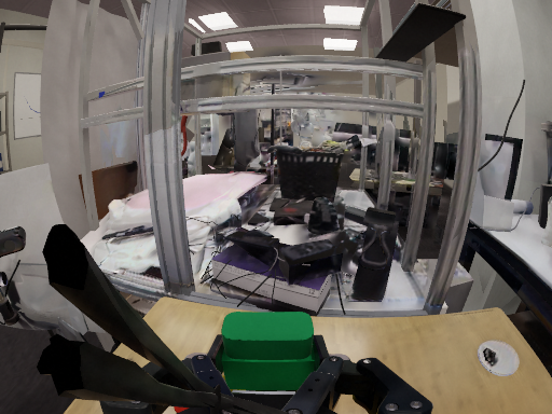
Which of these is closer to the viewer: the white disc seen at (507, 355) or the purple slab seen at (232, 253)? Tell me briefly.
The white disc is nearer the lens.

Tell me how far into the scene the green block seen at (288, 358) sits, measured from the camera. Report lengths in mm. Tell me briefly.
I'd estimate 147 mm.

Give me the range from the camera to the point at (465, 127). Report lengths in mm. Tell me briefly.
I'd estimate 373 mm.

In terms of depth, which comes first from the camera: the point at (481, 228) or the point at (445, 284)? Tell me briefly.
The point at (445, 284), by the look of it.

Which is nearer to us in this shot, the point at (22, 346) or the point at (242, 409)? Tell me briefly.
The point at (242, 409) is closest.

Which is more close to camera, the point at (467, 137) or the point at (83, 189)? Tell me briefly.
Closer: the point at (467, 137)

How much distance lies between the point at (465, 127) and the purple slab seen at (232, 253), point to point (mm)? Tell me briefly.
It's about 601 mm.

